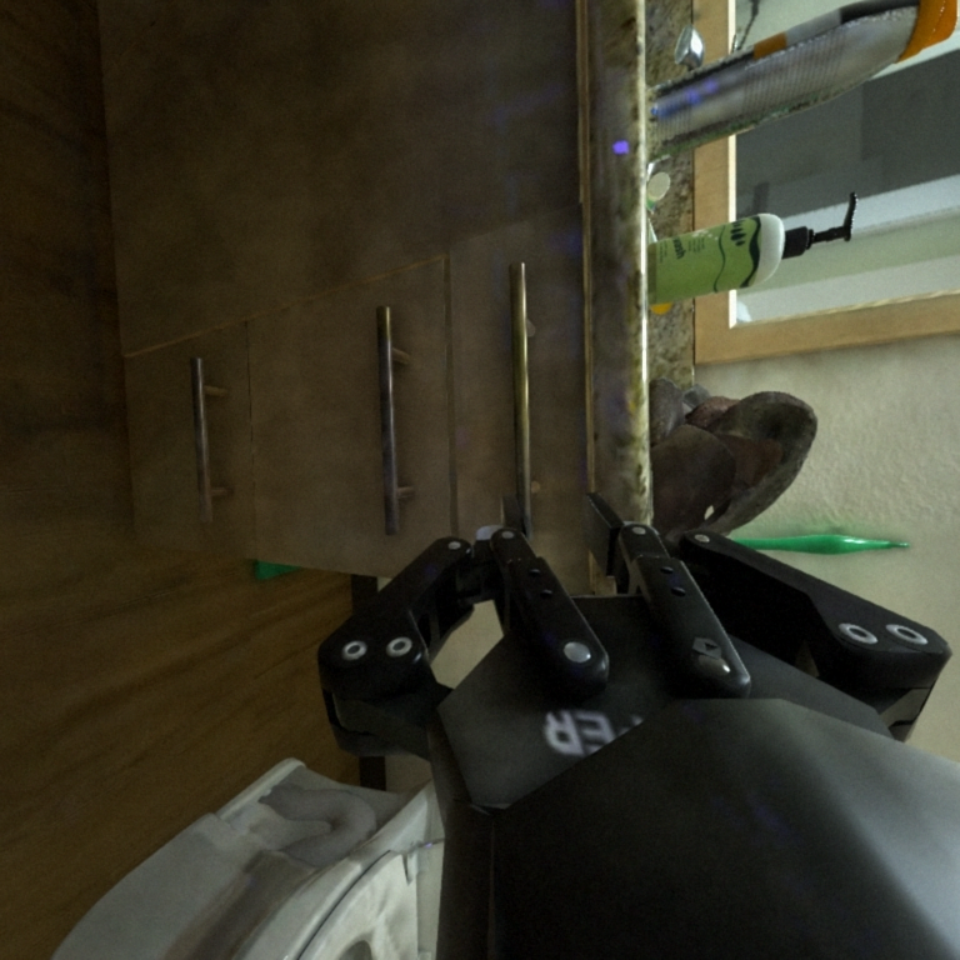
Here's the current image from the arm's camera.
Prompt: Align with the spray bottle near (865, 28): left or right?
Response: right

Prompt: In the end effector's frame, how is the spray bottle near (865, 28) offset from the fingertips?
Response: Right by 23.7 cm, then up by 28.3 cm, then forward by 18.9 cm.

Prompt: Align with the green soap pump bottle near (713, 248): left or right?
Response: right

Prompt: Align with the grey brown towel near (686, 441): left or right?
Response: right

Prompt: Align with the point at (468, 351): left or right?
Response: left

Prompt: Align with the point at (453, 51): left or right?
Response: left

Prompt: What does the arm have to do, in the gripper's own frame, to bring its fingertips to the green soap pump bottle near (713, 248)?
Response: Right by 21.0 cm, then up by 17.1 cm, then forward by 28.0 cm.

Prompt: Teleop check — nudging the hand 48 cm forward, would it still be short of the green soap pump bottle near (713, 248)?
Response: No.

